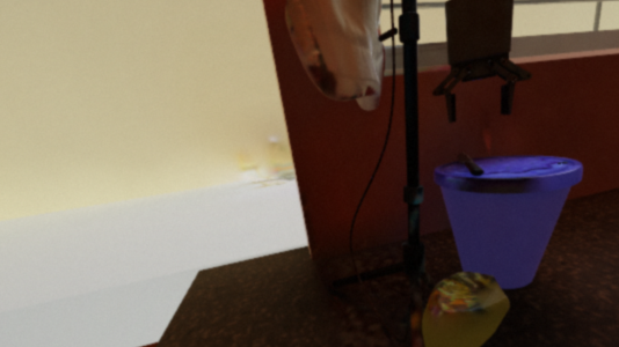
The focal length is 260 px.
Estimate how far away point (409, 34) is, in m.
0.30
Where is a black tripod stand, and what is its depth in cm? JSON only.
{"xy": [412, 265], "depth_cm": 39.0}
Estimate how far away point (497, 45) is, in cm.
41.6
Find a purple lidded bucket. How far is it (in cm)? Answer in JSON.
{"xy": [515, 250], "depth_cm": 43.9}
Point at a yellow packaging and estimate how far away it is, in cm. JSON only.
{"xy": [449, 320], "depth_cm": 29.0}
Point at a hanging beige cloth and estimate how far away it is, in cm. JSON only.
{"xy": [328, 28], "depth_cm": 40.2}
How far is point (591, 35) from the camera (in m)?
0.71
